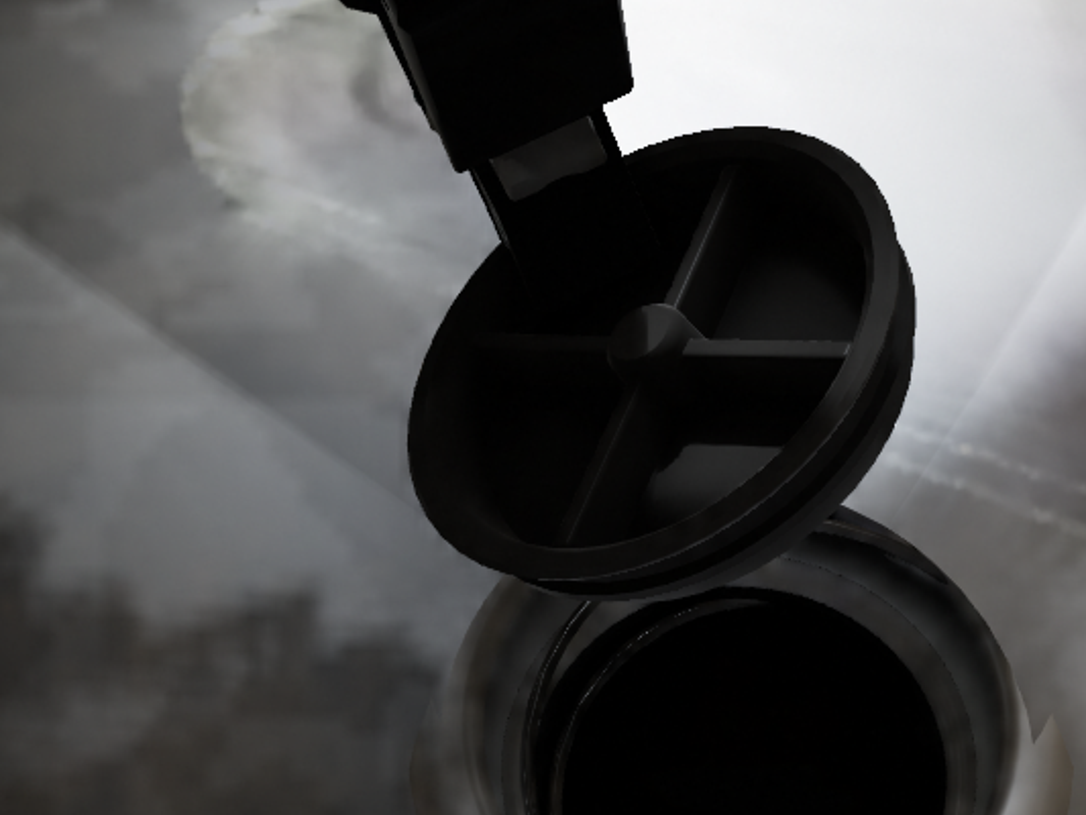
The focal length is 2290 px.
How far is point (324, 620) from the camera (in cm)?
39.5
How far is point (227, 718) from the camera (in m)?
0.385
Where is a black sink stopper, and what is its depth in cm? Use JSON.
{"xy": [636, 463], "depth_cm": 33.0}
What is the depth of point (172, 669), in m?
0.388
